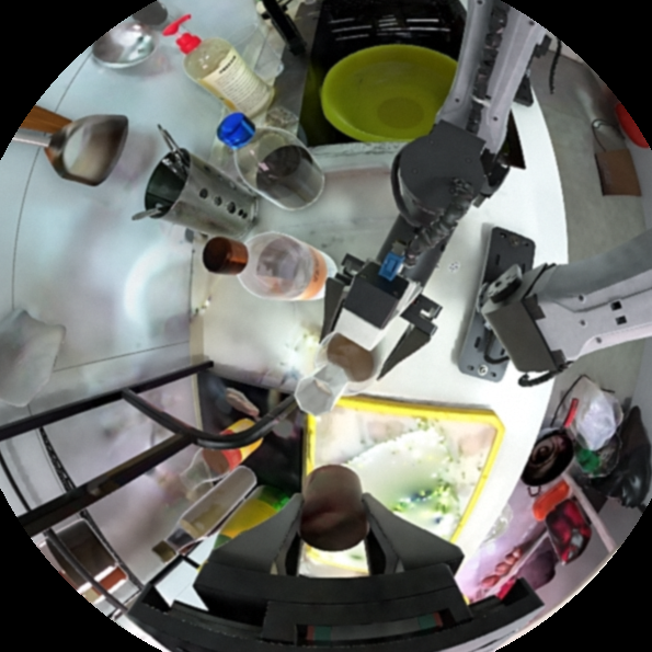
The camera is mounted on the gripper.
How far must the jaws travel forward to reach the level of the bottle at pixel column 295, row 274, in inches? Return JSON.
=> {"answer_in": 4.3}
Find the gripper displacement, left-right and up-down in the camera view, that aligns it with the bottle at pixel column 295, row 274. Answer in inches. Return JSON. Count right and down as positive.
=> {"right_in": -1.3, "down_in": -5.5}
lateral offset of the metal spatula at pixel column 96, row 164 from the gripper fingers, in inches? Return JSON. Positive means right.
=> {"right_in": -10.5}
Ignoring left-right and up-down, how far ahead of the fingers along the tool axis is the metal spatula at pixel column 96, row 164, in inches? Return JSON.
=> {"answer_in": 1.8}
